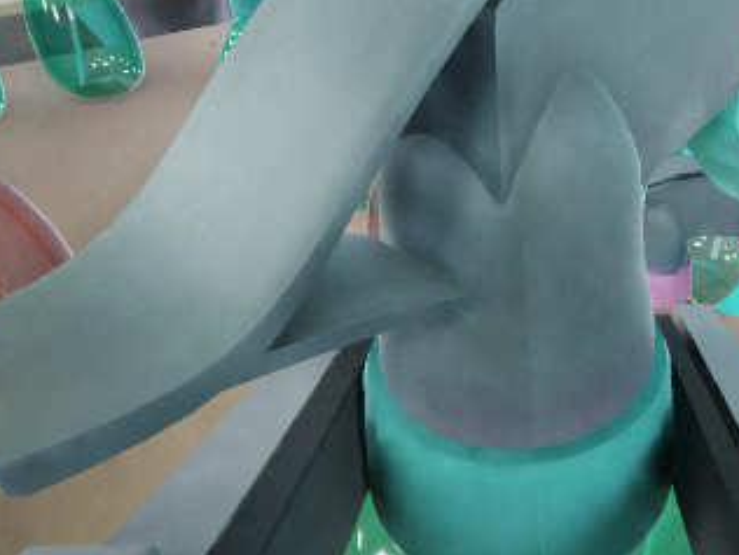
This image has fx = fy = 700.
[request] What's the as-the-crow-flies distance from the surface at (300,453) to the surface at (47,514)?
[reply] 0.384 m
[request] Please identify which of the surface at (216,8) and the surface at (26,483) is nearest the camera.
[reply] the surface at (26,483)
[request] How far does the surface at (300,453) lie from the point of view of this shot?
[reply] 0.056 m
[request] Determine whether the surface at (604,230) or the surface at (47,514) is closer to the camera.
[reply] the surface at (604,230)
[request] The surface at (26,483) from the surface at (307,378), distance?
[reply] 0.036 m
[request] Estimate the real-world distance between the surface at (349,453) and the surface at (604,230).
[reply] 0.031 m
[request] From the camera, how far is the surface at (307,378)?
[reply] 0.067 m
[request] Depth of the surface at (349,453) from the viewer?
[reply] 0.064 m
